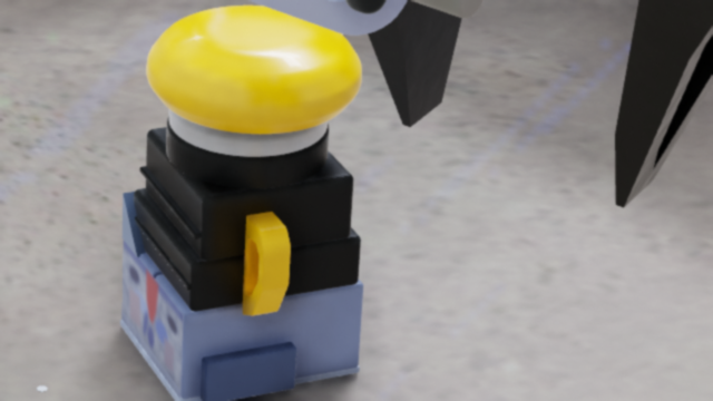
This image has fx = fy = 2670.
Would you say the spot at pixel (173, 195) sits under 1000 millimetres away from the camera? (Y/N)
Y
Would you say the spot at pixel (650, 61) sits under 200 millimetres away from the camera? (Y/N)
N
Would you say the spot at pixel (530, 59) sits under 1000 millimetres away from the camera? (Y/N)
Y
